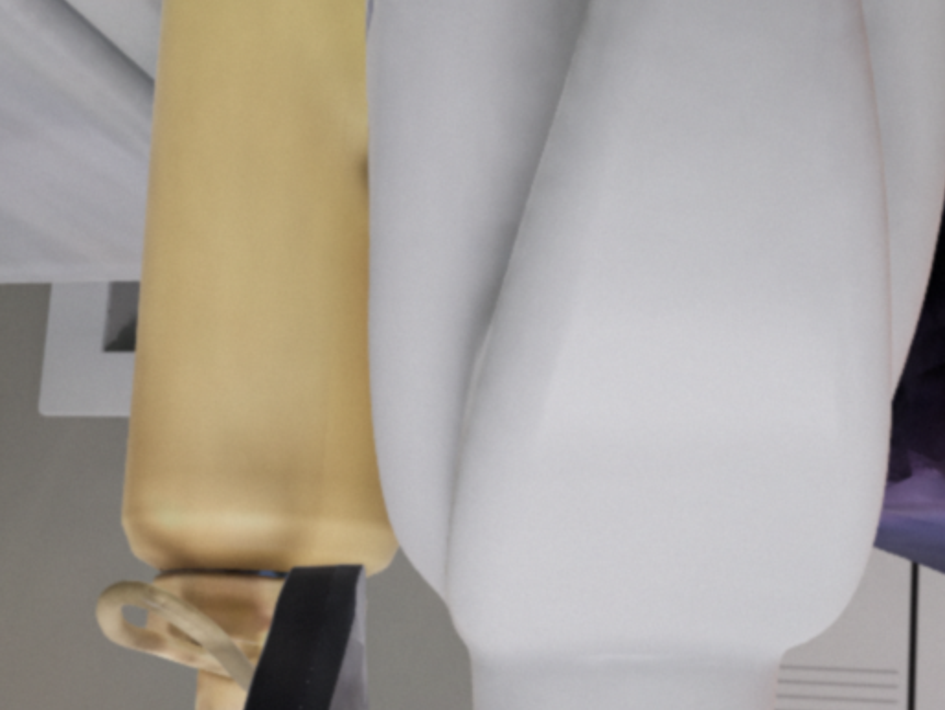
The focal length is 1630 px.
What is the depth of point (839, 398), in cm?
22.5
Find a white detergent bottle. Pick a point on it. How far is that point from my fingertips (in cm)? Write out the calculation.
Where the fingertips would meet: pixel (775, 596), depth ≈ 17.0 cm
White detergent bottle: pixel (712, 195), depth ≈ 21.6 cm
Ahead = object depth - fingertip depth = 21.6 - 17.0 = 4.6 cm
Right of the fingertips ≈ -0.1 cm
Down from the fingertips ≈ -5.1 cm
Straight-line distance = sqrt(ahead^2 + right^2 + down^2) = sqrt(4.6^2 + (-0.1)^2 + (-5.1)^2) = 6.9 cm
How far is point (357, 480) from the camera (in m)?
0.495
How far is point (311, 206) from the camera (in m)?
0.496
